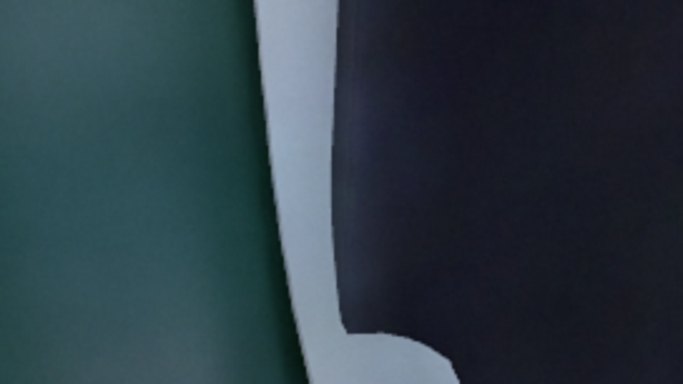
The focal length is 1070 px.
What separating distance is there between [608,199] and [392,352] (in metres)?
0.030

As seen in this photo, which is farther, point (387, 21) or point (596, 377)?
point (596, 377)

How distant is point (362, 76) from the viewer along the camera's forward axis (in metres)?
0.105

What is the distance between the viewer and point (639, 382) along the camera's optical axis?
0.128 meters

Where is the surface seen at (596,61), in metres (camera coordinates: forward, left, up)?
(0.114, -0.027, 0.014)

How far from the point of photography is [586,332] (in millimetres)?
123

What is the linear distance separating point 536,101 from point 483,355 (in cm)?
2.9

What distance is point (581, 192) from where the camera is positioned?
4.63 inches

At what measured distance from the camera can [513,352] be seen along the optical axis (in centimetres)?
12.0

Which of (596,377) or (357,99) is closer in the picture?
(357,99)

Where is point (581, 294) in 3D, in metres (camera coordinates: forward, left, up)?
(0.121, -0.027, -0.012)

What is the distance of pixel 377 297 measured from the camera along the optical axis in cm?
11.2

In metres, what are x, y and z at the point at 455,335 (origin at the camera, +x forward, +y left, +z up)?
(0.117, -0.013, -0.016)

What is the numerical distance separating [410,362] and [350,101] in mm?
29

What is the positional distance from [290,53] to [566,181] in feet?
0.110

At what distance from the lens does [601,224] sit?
4.72 inches

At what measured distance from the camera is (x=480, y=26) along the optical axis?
0.108 metres

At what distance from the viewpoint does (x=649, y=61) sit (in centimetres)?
11.6

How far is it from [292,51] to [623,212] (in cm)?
4.2
